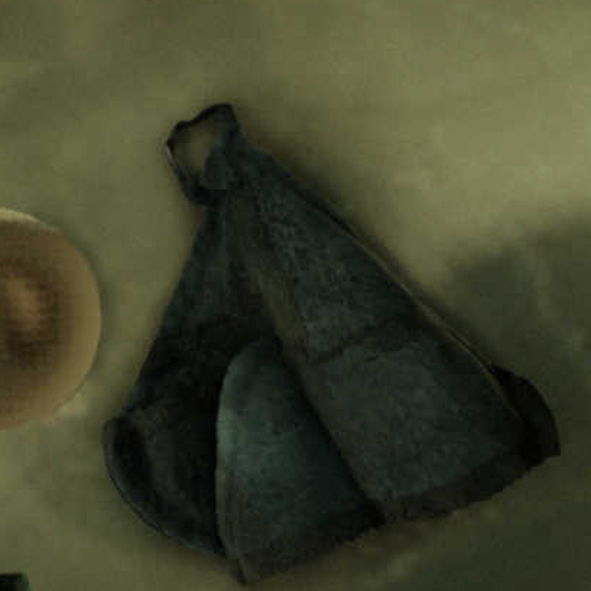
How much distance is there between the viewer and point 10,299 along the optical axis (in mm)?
412

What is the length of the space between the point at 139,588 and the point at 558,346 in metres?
0.237

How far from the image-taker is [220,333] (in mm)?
403

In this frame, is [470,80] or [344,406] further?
[470,80]

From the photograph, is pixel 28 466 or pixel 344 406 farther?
pixel 28 466

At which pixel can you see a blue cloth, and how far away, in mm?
(246, 415), 380 mm

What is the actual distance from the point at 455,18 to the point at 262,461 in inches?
9.15

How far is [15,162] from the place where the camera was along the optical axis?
41.1 centimetres

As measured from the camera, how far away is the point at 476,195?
1.332 ft

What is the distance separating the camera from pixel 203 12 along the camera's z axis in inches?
15.97

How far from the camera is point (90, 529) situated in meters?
0.412

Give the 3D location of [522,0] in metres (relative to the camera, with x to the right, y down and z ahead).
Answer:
(0.111, -0.144, 0.401)

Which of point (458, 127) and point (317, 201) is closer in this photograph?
point (317, 201)

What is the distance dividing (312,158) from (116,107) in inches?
3.95

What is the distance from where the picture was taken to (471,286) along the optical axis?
1.334 feet

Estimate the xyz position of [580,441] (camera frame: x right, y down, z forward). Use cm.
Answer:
(13.7, 7.0, 40.1)

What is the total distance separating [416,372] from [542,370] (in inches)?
3.66

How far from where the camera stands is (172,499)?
0.389m
